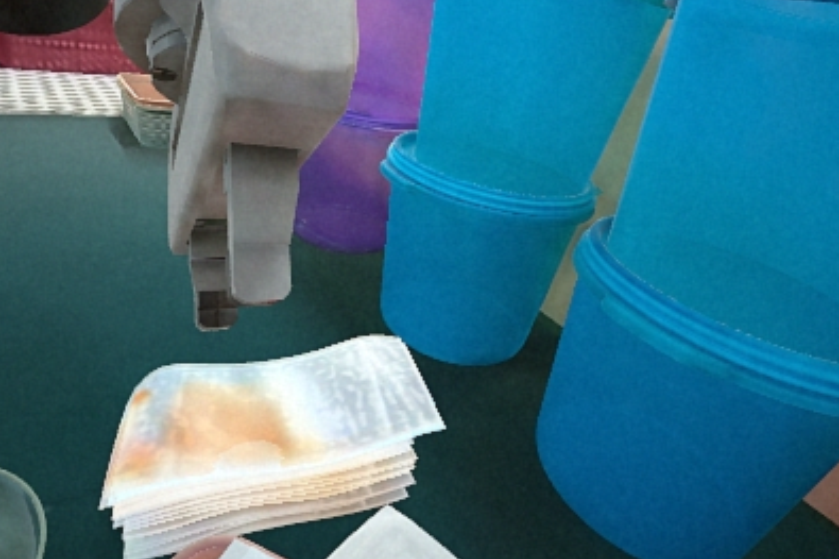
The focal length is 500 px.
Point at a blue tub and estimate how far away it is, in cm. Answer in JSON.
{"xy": [510, 122], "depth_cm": 39.5}
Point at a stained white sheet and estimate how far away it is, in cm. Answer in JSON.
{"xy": [175, 413], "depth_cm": 32.7}
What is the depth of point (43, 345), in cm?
42.8
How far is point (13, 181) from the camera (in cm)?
69.3
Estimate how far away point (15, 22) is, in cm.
26.2
